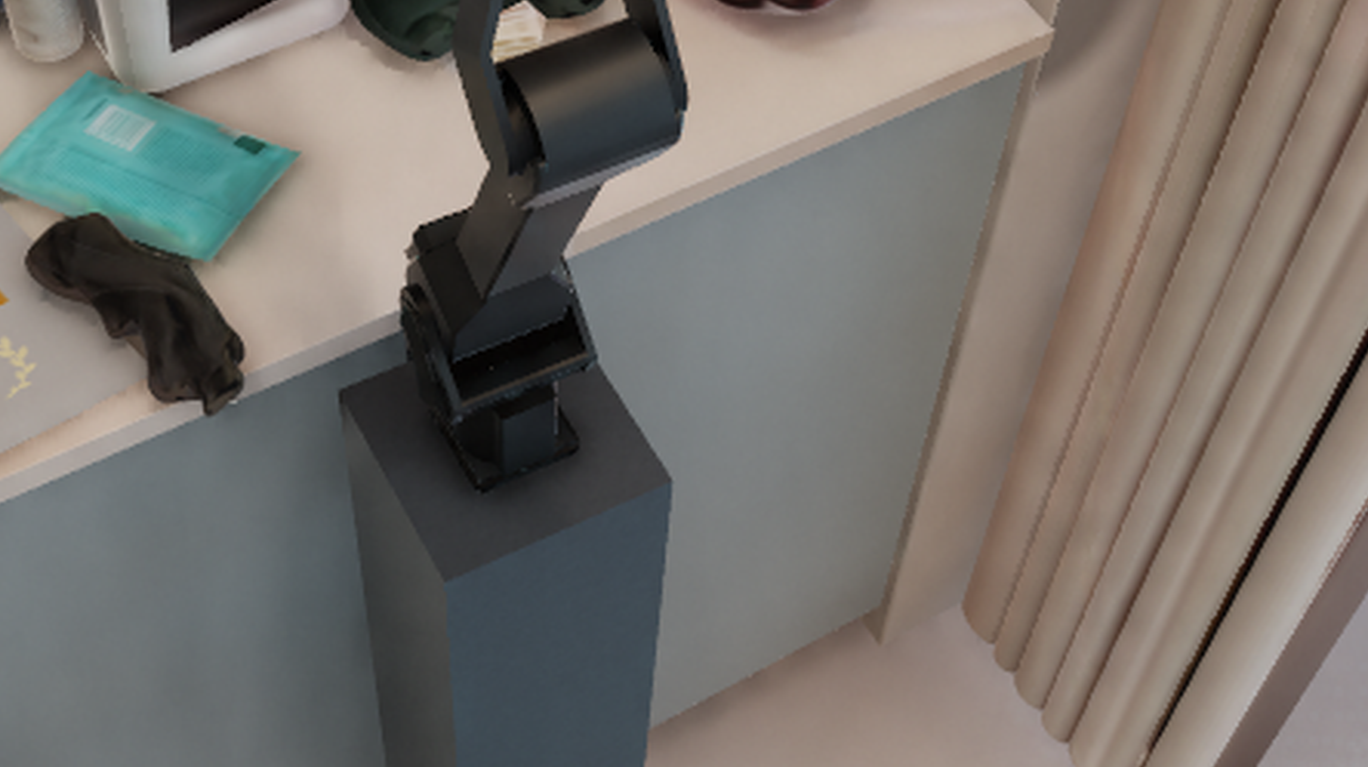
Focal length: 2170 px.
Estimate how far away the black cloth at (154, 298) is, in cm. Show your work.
Actual size ~ 5.8 cm
Endpoints: (115, 338), (189, 264)
Size in pixels = sqrt((189 - 115)**2 + (338 - 264)**2) = 105 px
Depth = focal length * actual size / size in pixels = 2170 * 5.8 / 105 = 119.9 cm
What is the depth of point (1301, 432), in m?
1.54
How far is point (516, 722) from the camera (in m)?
1.35
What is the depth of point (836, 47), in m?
1.42
